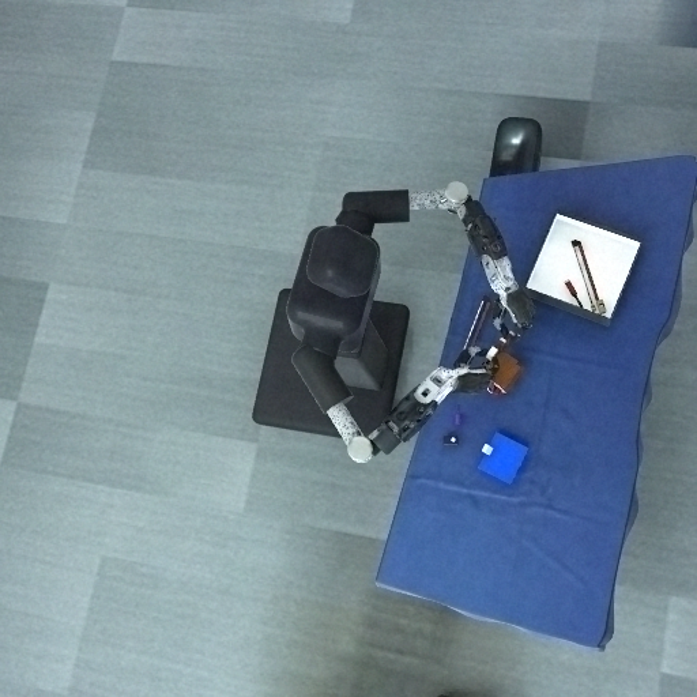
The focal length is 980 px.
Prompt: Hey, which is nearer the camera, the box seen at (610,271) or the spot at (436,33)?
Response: box seen at (610,271)

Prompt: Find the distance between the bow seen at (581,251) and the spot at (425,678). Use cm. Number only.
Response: 153

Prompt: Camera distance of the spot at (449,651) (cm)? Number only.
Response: 330

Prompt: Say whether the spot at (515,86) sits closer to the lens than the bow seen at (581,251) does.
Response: no

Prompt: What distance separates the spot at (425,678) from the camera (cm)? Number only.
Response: 330

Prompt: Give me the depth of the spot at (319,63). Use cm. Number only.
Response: 397

